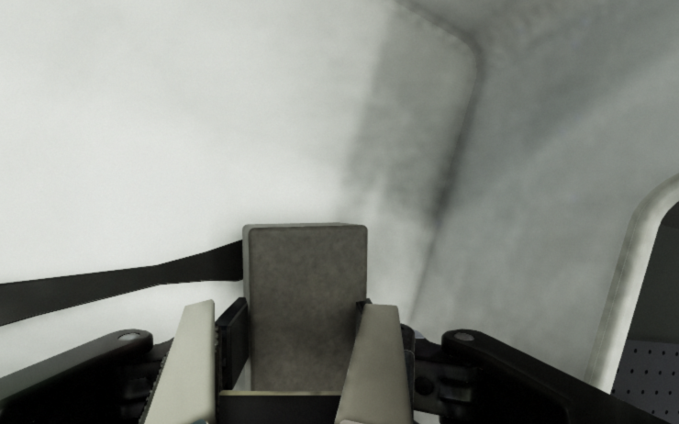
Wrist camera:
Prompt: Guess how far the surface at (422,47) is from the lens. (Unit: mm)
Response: about 179 millimeters

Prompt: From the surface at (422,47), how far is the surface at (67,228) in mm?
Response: about 190 millimeters

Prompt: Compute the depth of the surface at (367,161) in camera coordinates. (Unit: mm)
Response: about 167 millimeters

